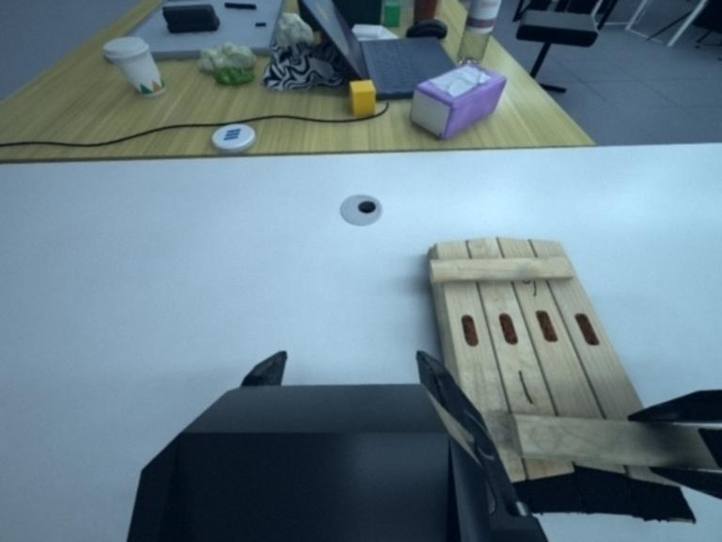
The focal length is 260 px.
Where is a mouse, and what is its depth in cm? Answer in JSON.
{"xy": [439, 30], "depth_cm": 67.8}
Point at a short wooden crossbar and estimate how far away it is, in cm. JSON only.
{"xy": [528, 438], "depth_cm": 16.6}
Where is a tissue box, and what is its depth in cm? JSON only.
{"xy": [440, 113], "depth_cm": 42.5}
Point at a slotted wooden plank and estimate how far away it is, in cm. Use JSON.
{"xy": [535, 301], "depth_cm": 24.7}
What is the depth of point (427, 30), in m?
0.68
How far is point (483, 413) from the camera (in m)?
0.20
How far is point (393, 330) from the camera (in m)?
0.27
